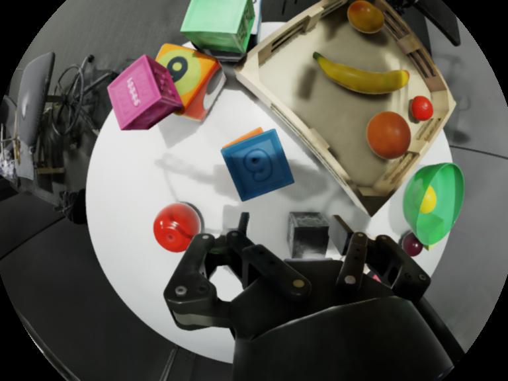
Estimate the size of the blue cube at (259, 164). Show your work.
Real size ≈ 5.3 cm
Edge pixels: (230, 176), (285, 155)
Size in pixels = √((285 - 230)² + (176 - 155)²) = 59 px
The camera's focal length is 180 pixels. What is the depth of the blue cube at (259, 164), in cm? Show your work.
Depth = focal length × real size / size in pixels = 180 × 5.3 / 59 = 16.2 cm
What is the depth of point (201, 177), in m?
0.283
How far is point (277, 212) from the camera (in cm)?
29.5
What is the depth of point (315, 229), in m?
0.244
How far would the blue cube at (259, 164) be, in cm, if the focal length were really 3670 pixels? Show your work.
Depth = focal length × real size / size in pixels = 3670 × 5.3 / 59 = 329.7 cm
